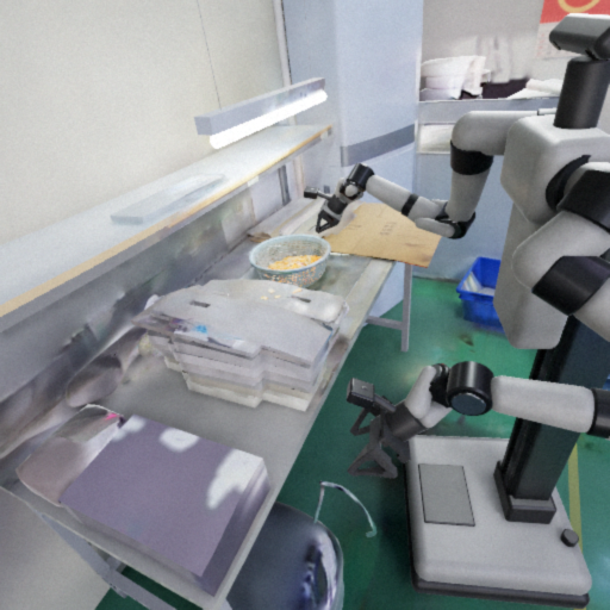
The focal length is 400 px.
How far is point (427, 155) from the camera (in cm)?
224.8
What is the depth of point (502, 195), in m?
2.19
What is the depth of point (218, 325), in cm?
85.2
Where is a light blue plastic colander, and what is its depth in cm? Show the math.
Position in the image: (322, 246)
Edges: (252, 250), (326, 265)
Apparent size = sqrt((326 - 252)**2 + (265 - 250)**2) = 76 px
True size ~ 25.9 cm
Distance from the camera = focal length * true size / apparent size = 400 * 25.9 / 76 = 136.3 cm
